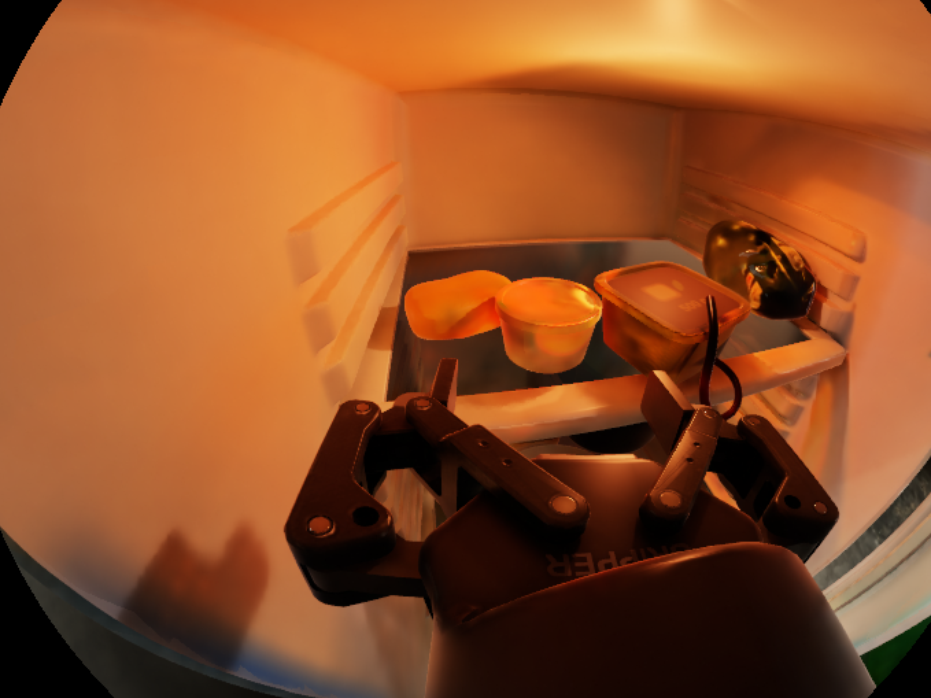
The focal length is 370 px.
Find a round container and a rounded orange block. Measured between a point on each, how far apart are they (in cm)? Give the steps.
Round container: at (545, 342), depth ~ 25.2 cm
Rounded orange block: at (435, 305), depth ~ 29.3 cm
Difference in the image plane ~ 8.6 cm
Depth difference = 29.3 - 25.2 = 4.1 cm
Total distance = sqrt(difference in the image plane**2 + depth difference**2) = sqrt(8.6**2 + 4.1**2) = 9.5 cm
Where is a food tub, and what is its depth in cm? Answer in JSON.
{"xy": [684, 314], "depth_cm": 23.4}
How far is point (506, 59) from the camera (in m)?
0.243
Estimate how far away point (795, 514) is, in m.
0.062
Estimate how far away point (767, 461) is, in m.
0.089
